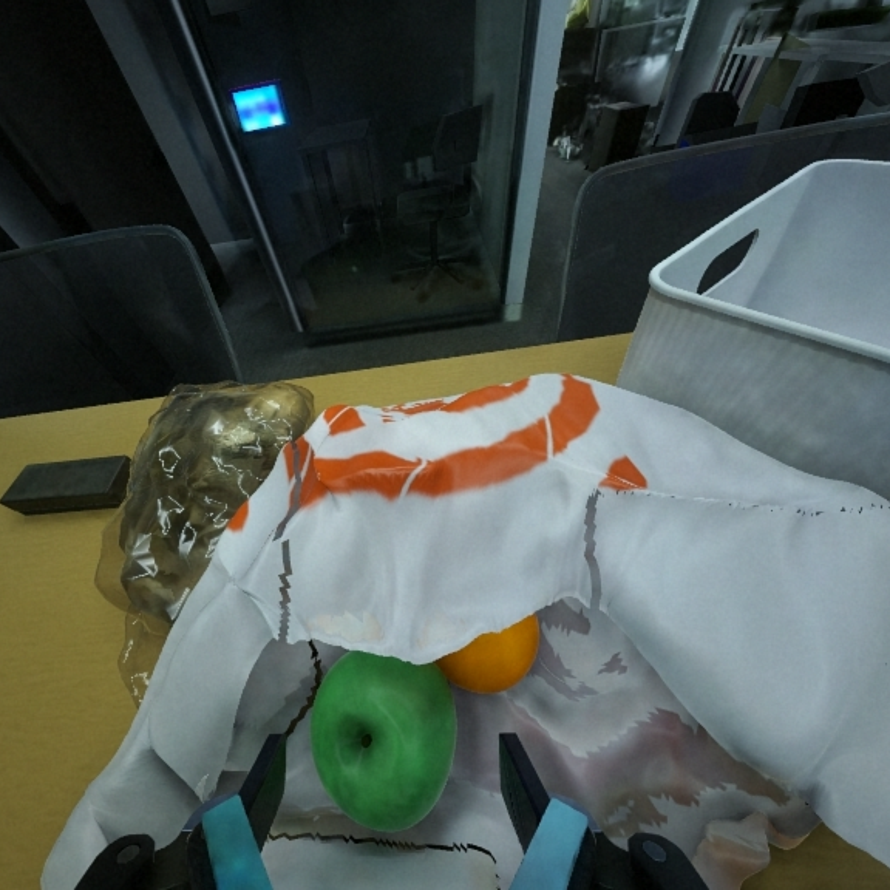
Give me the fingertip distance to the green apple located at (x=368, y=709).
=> 2 centimeters
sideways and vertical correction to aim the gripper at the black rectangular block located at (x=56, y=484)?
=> left by 36 centimeters, up by 11 centimeters
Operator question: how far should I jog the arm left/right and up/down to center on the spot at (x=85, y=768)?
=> left by 21 centimeters, down by 8 centimeters
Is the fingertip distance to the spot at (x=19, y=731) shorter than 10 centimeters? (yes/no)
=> no
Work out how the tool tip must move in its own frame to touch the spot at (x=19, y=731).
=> left by 28 centimeters, down by 7 centimeters, forward by 11 centimeters
